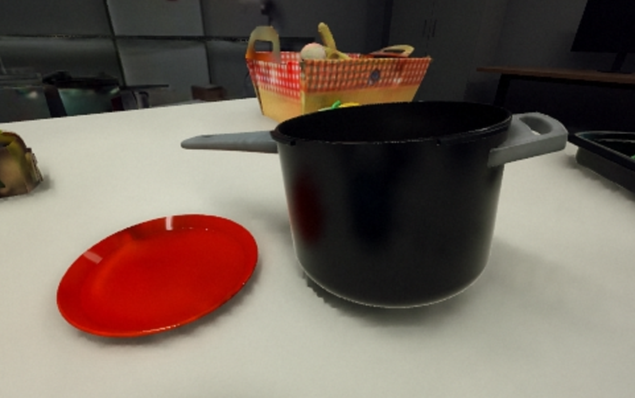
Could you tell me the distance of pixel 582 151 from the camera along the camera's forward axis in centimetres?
34.6

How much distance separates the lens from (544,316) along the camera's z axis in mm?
158

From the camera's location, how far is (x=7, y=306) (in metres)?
0.153

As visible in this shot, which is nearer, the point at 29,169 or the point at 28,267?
the point at 28,267

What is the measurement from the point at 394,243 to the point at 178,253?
13.6cm

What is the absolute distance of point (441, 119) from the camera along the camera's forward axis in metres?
0.190

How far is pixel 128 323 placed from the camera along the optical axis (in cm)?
14.5

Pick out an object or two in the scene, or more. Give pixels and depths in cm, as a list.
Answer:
- black pot (370, 193): 11.6 cm
- red saucer (161, 258): 18.7 cm

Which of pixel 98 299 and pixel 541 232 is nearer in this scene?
pixel 98 299

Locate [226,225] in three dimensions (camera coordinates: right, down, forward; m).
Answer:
(-0.063, 0.016, 0.213)

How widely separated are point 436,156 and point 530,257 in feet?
0.464

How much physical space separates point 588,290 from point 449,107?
127 mm

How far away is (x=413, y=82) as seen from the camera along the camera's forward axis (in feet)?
1.679

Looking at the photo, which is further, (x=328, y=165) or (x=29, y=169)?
(x=29, y=169)

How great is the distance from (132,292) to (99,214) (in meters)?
0.104

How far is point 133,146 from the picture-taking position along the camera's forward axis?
1.231ft

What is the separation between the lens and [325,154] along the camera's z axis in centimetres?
11.7

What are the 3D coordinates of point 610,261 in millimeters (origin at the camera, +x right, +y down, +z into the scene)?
(185, 38, 200)
